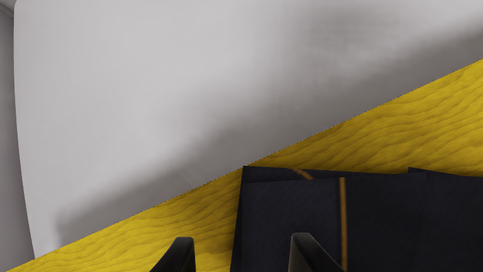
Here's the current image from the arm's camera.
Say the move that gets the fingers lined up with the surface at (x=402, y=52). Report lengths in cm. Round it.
right: 12 / up: 6
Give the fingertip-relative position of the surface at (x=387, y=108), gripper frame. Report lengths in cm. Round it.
right: 7 / up: 4 / forward: 5
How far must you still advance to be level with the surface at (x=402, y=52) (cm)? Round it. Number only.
15
